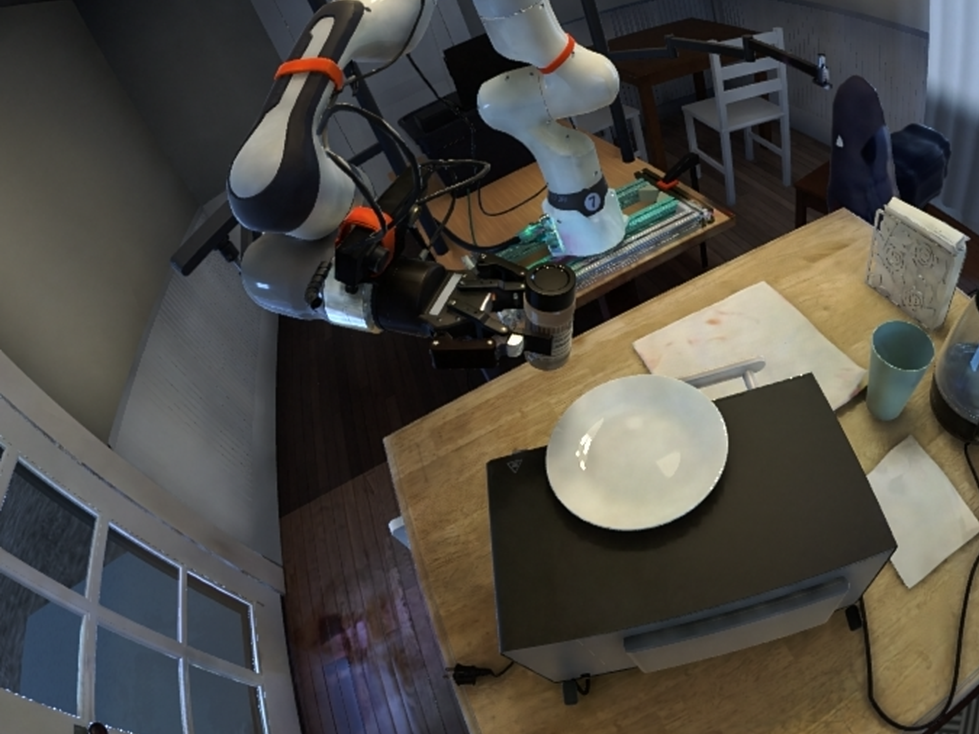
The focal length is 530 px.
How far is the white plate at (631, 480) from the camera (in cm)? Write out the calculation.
Real size ≈ 17.1 cm
Edges: (555, 493), (719, 411)
Size in the image = √((719 - 555)² + (493 - 411)²) = 183 px
Depth = focal length × real size / size in the image = 530 × 17.1 / 183 = 49.5 cm
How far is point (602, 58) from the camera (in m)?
0.765
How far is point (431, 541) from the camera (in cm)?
75.1
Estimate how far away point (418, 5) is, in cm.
45.4
